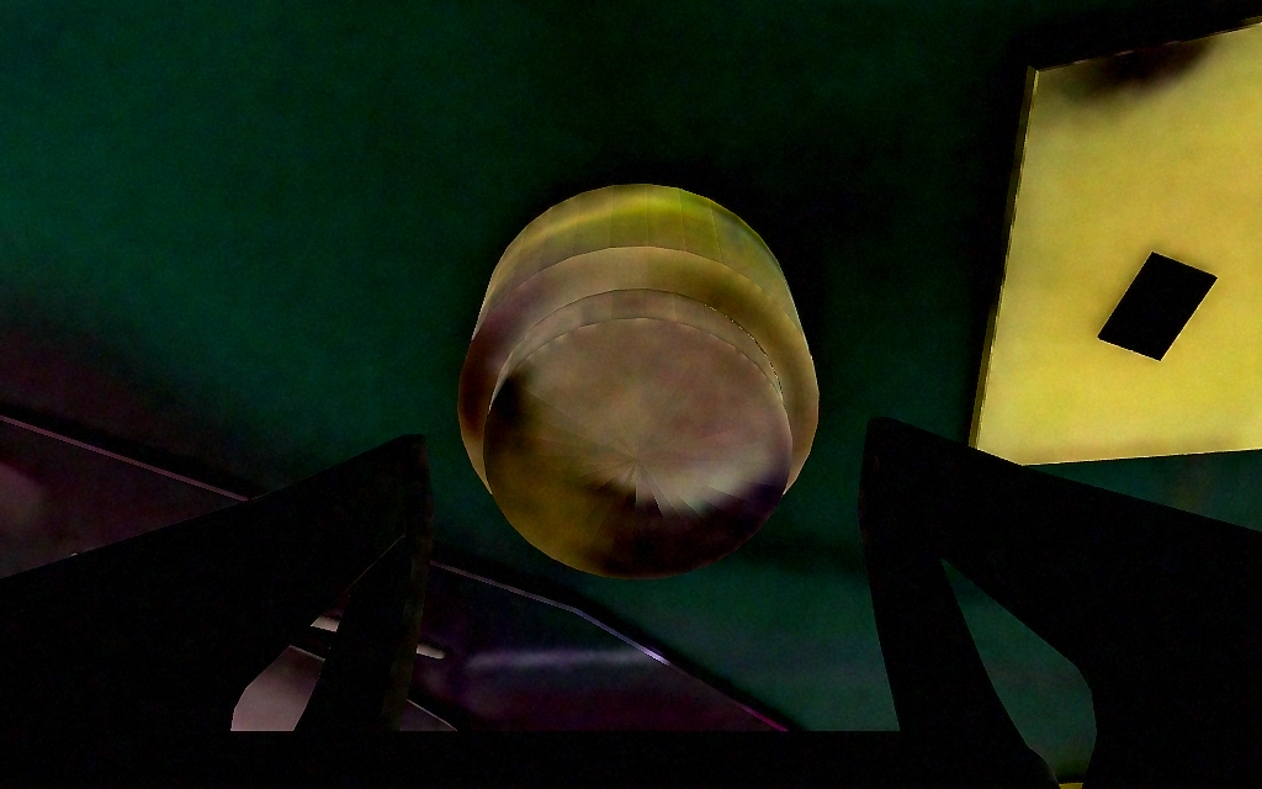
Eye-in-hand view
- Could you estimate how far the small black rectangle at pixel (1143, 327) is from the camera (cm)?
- 15.7 centimetres
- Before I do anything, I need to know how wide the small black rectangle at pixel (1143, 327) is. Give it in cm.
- 1.5 centimetres
